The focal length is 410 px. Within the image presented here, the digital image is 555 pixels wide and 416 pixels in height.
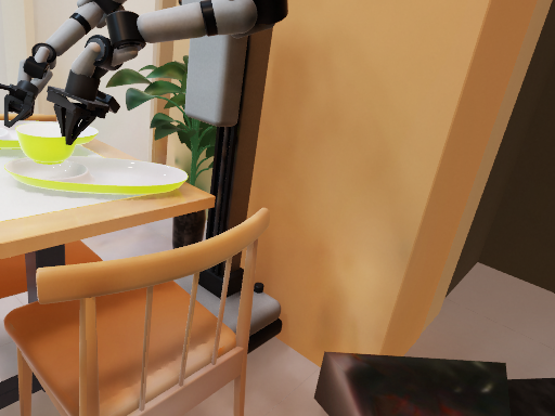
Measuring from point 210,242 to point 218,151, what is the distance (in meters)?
0.717

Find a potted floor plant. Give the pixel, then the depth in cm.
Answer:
(193, 137), 188.7 cm

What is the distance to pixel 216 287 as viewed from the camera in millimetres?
1527

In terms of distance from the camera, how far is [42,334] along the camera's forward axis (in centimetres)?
86.2

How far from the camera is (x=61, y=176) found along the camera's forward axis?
911 mm

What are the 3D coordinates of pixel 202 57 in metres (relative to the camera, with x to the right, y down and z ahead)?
(-0.220, -0.438, 1.184)

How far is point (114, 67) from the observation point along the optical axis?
803 millimetres

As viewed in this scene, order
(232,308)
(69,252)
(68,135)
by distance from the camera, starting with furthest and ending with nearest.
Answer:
(232,308) > (69,252) > (68,135)

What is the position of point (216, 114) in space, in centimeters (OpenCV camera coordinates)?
(-18.0, -27.5, 119.4)

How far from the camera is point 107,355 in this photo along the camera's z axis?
32.89 inches

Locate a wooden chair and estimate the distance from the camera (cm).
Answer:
(98, 325), 90.7 cm

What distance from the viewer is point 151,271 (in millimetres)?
641

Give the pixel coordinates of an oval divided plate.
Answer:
[156, 180]

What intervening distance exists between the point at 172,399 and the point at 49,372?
24.3 cm

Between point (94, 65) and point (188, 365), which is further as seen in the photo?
point (188, 365)

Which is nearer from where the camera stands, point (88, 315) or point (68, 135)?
point (88, 315)

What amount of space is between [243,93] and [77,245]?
73.0 centimetres

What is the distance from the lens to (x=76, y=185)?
0.819 m

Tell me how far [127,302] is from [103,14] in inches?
36.77

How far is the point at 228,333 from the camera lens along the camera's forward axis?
0.970 meters
